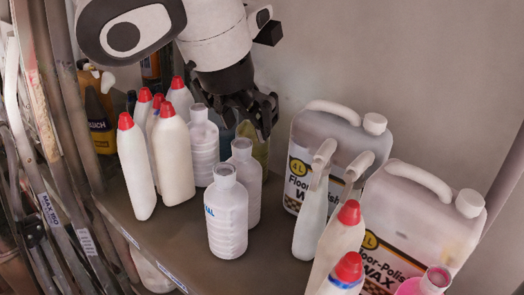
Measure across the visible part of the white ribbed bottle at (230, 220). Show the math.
Real size ≈ 8.1 cm
Edges: (206, 220), (247, 220)
Size in pixels = 247 − 206 = 41 px
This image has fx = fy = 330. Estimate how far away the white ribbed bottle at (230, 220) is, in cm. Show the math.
Distance = focal length × real size / size in pixels = 330 × 8.1 / 41 = 65.2 cm
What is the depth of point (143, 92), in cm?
68.6
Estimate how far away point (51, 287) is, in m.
0.733
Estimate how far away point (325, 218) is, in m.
0.650
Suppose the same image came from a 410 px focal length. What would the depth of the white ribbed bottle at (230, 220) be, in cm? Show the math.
Distance = focal length × real size / size in pixels = 410 × 8.1 / 41 = 81.0 cm
